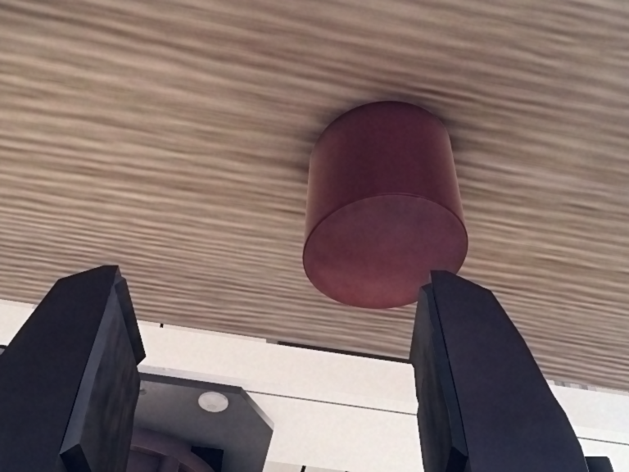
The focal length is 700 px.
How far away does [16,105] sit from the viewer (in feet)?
0.625

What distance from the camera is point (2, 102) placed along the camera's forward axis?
19.0 cm

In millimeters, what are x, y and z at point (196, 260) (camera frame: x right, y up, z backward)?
(-39, -8, -227)

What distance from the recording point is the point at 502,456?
0.092 m

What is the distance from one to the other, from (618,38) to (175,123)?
0.116 meters

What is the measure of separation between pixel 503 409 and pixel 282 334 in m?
0.158

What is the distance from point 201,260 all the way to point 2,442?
0.136 meters

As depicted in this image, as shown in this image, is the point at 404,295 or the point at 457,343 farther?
the point at 404,295

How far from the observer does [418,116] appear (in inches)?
7.11

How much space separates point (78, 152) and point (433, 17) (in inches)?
4.17

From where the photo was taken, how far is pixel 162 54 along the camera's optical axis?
0.178 meters

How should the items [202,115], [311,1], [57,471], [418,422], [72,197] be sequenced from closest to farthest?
[57,471]
[418,422]
[311,1]
[202,115]
[72,197]

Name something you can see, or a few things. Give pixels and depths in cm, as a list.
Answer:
- dark red cylinder [371, 169]: 16.3 cm

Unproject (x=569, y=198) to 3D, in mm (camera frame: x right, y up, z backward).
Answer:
(75, 11, -204)

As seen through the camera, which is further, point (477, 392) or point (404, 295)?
point (404, 295)

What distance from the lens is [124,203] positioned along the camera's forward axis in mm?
212

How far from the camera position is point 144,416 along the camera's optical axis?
0.293 metres

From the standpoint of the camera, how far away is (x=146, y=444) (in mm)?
294
